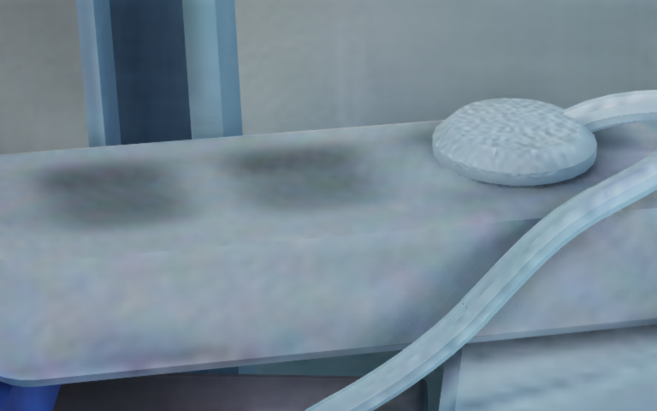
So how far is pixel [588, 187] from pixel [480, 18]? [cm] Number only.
10.1
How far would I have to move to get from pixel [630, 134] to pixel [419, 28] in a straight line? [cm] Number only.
8.6
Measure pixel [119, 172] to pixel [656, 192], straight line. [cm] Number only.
12.1
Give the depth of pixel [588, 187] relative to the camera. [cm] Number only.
58.4
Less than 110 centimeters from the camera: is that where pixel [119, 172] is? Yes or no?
yes
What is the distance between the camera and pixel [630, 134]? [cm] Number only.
61.1
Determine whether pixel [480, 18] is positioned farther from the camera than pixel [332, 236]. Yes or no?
yes
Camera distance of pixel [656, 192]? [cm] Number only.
58.4
